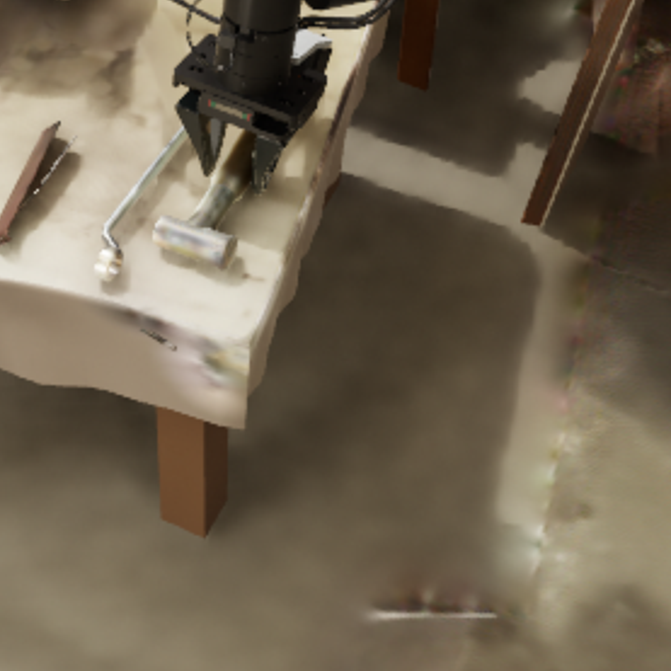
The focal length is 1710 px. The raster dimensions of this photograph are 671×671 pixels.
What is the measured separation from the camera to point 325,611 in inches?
59.29

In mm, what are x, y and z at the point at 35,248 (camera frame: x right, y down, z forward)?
(-228, -66, 1287)

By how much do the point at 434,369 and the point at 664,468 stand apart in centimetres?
23.0

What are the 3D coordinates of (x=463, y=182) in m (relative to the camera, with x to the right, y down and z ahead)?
(0.133, -0.159, 1.780)

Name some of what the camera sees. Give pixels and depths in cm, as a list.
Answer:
- hammer (199, 245): 126.8 cm

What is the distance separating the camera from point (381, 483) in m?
1.578

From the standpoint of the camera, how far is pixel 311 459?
1589 millimetres

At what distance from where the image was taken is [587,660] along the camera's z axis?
1492 millimetres

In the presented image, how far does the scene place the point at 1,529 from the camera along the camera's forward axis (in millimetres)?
1536

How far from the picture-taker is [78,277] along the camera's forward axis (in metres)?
1.273

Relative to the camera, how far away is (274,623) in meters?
1.498

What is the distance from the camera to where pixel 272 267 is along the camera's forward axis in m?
1.289

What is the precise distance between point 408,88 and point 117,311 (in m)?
0.685
